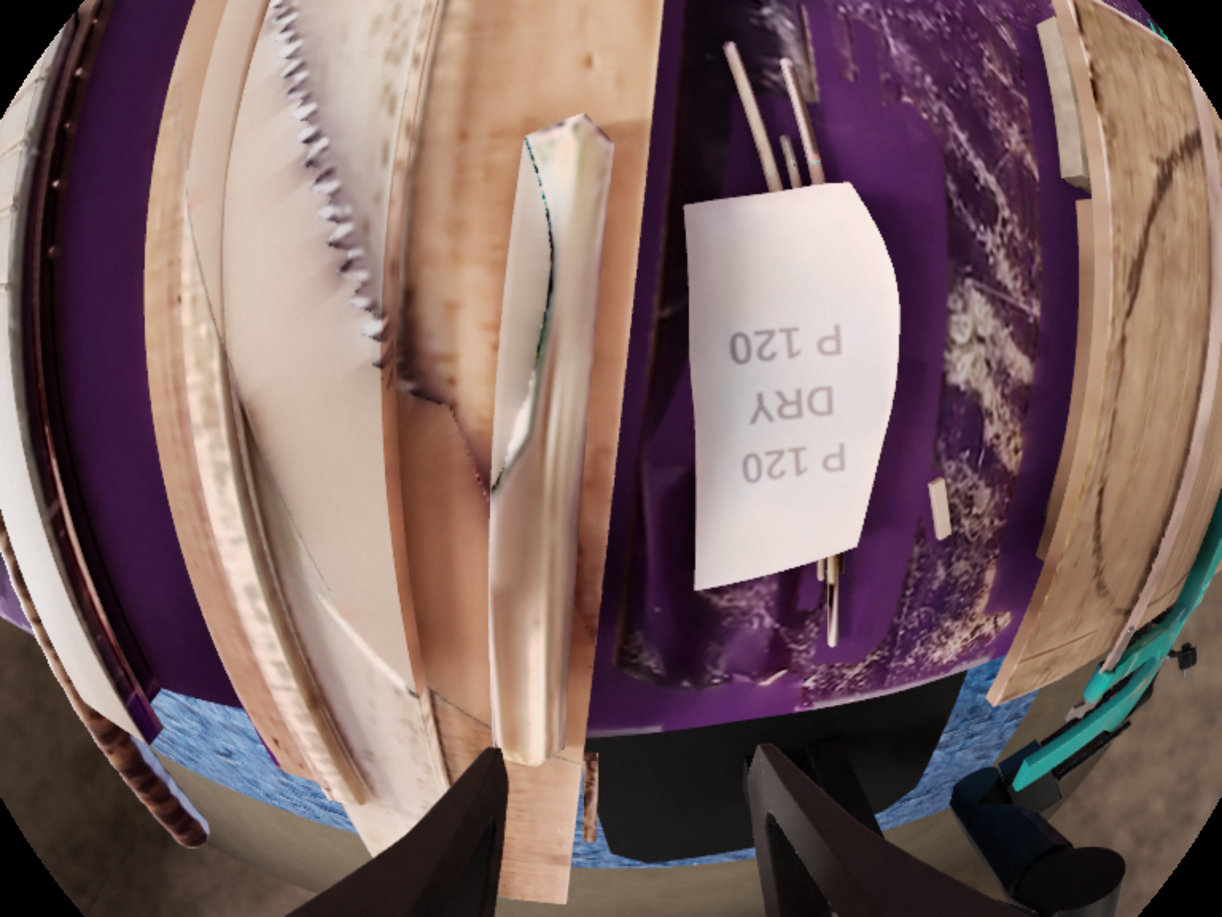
front-most of the long pale plank located at (309, 153), the teal hacksaw:
The long pale plank
the pale wood strip depth:
4 in
the thin sticks located at (770, 161) camera range:
4 in
